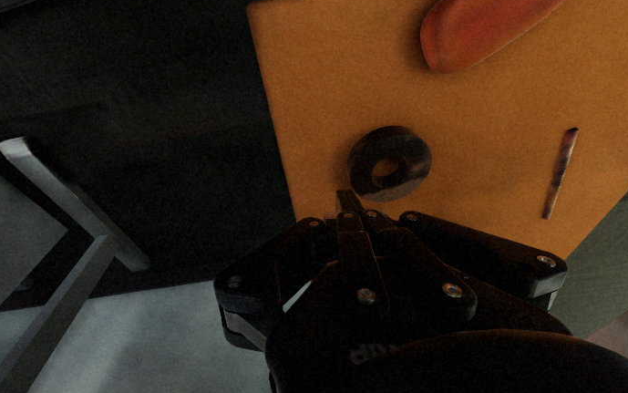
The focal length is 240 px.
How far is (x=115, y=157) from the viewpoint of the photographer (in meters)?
0.79

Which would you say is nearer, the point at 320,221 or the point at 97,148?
the point at 320,221

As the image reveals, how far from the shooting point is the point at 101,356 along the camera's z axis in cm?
94.2

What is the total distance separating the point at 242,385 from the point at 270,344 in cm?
99.2

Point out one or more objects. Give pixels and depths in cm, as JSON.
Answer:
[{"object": "orange-red rounded block", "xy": [458, 40], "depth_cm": 15.6}, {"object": "pencil", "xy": [565, 149], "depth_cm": 24.6}]

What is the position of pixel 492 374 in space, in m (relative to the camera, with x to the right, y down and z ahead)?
(0.023, 0.023, 0.034)

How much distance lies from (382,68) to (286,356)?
190 millimetres

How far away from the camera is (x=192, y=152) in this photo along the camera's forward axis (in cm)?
80.6

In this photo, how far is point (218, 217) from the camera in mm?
1011

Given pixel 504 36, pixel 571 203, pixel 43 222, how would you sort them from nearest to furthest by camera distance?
pixel 504 36, pixel 571 203, pixel 43 222

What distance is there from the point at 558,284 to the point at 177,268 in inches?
55.37

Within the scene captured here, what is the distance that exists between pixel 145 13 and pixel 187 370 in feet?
3.68

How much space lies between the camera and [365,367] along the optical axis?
0.134 ft

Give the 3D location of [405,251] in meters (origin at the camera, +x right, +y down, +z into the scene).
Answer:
(0.033, 0.020, 0.091)

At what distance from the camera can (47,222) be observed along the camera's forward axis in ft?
2.81

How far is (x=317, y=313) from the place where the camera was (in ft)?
0.25

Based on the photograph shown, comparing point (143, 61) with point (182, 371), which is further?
point (182, 371)

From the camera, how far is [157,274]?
1197 mm
